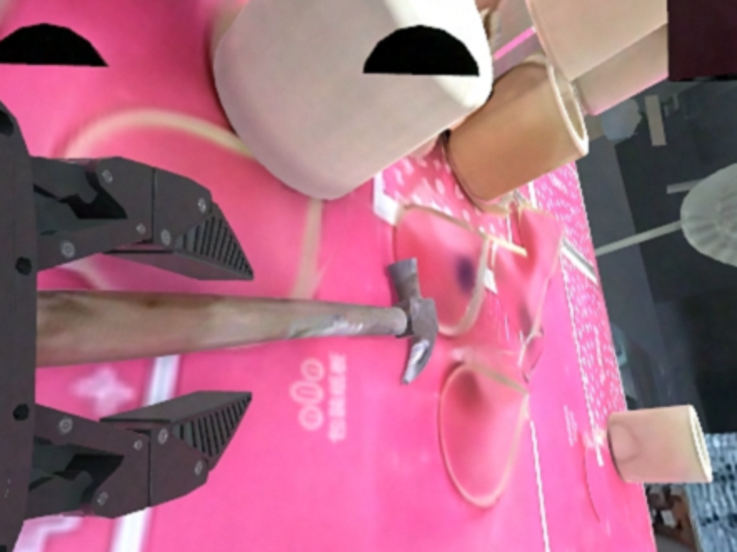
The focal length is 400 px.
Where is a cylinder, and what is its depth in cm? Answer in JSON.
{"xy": [657, 457], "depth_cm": 65.5}
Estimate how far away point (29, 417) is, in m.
0.068
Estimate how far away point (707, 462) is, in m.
0.682
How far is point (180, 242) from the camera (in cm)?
13.9
